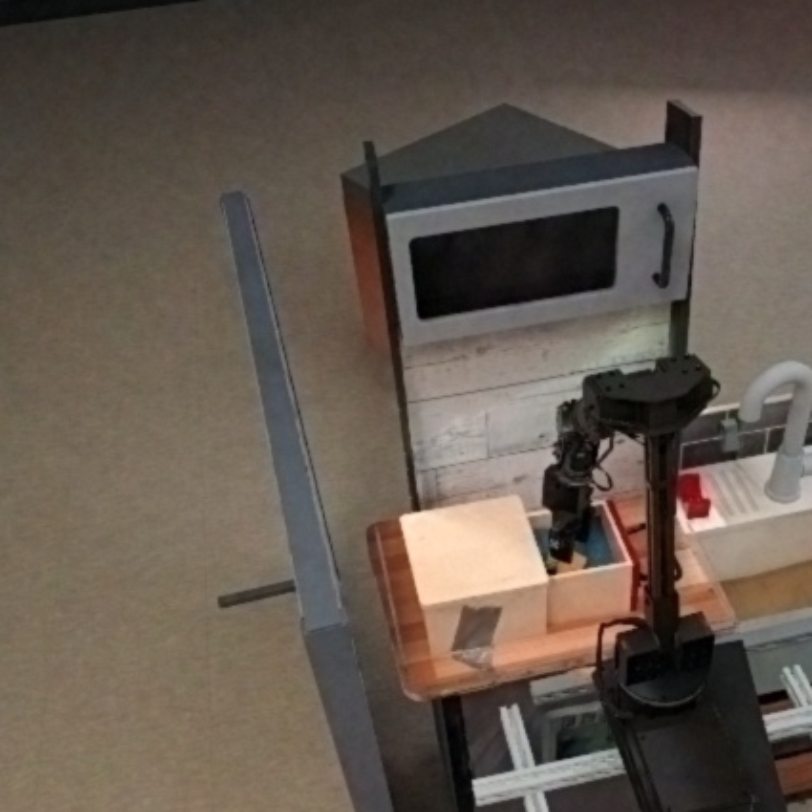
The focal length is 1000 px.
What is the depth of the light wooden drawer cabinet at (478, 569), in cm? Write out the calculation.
True size ≈ 17.6 cm
Endpoints: (463, 504), (496, 643)
Apparent size = sqrt((496 - 463)^2 + (643 - 504)^2) = 143 px
Distance from the camera = focal length * true size / apparent size = 1000 * 17.6 / 143 = 123.1 cm
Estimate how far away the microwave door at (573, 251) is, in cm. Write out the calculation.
True size ≈ 31.8 cm
Endpoints: (394, 280), (693, 233)
Apparent size = sqrt((693 - 394)^2 + (280 - 233)^2) = 303 px
Distance from the camera = focal length * true size / apparent size = 1000 * 31.8 / 303 = 105.0 cm
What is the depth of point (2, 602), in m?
2.039
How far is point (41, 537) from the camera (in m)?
2.164
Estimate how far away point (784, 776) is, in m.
1.571
